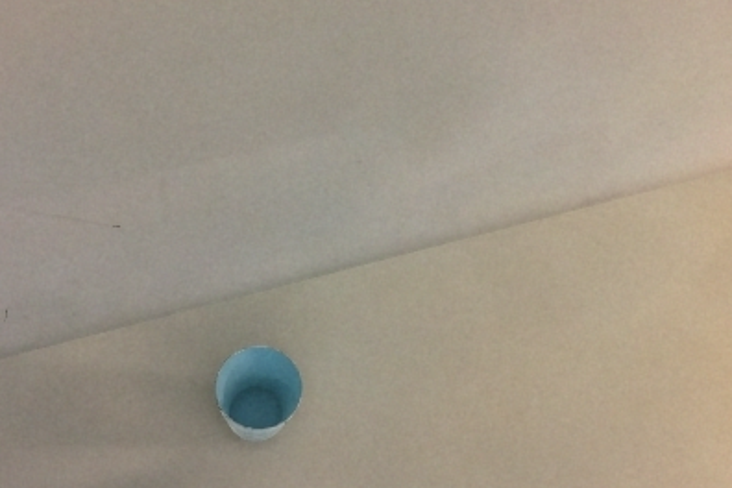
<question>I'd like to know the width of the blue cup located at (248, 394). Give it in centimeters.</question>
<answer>8.0 cm</answer>
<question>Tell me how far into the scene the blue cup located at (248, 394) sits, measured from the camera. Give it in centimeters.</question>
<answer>73.9 cm</answer>
